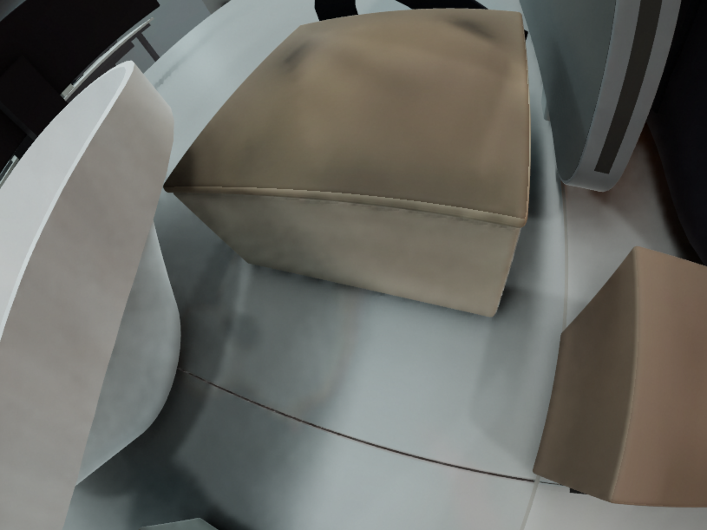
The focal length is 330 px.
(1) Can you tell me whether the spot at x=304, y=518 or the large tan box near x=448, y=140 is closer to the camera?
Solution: large tan box near x=448, y=140
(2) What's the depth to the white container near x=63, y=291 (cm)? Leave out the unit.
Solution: 4.5
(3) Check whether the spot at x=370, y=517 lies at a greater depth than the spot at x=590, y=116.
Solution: yes
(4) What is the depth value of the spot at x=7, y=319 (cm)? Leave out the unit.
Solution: 3.3
